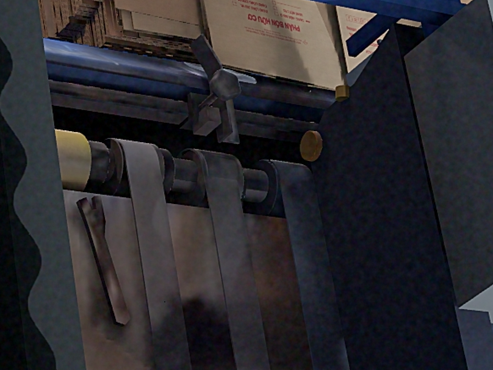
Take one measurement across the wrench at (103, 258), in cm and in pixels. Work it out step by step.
True size ≈ 22.5 cm
Edges: (89, 204), (120, 325)
Size in pixels = √((120 - 89)² + (325 - 204)²) = 125 px
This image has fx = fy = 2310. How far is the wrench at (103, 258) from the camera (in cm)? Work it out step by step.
Depth = focal length · true size / size in pixels = 2310 · 22.5 / 125 = 415.8 cm
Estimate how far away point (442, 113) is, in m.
4.00
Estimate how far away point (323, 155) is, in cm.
425.3
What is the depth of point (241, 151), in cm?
457.4
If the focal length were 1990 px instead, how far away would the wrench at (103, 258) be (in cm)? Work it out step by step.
Depth = focal length · true size / size in pixels = 1990 · 22.5 / 125 = 358.2 cm
